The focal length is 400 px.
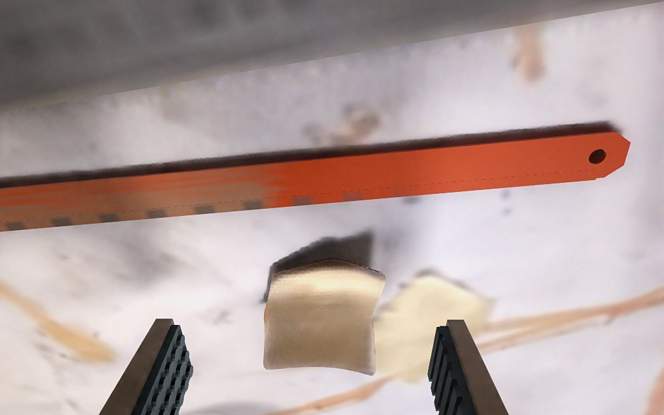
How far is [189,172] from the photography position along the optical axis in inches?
3.91

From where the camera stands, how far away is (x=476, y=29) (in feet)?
0.27

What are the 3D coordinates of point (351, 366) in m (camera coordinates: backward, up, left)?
(-0.118, -0.047, -0.006)

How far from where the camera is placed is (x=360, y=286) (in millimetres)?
116

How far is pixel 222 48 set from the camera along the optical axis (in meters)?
0.09

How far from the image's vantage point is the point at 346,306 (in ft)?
0.41

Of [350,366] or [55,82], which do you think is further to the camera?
[350,366]

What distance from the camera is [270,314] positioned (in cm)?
12.3

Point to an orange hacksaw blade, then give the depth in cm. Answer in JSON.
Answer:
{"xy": [502, 171], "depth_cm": 9.9}

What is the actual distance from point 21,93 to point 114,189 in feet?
0.09

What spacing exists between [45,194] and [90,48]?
0.137 ft

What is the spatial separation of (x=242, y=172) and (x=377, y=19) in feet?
0.15

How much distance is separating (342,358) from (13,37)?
0.11m

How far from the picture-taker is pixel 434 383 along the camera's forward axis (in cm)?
10.3

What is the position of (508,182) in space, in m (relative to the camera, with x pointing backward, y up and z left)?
(-0.101, 0.006, -0.044)

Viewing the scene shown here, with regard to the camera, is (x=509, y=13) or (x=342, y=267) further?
(x=342, y=267)

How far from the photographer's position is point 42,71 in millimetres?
87
